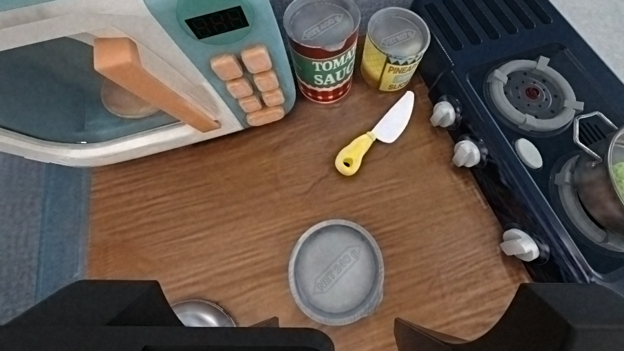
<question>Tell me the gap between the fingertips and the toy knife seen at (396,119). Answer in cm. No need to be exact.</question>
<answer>20 cm.</answer>
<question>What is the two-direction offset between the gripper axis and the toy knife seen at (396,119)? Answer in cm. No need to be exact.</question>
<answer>7 cm to the right, 12 cm up.</answer>
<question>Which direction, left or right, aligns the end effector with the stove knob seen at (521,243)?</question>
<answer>Right.</answer>
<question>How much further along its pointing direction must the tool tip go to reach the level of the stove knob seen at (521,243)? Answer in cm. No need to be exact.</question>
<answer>5 cm.</answer>
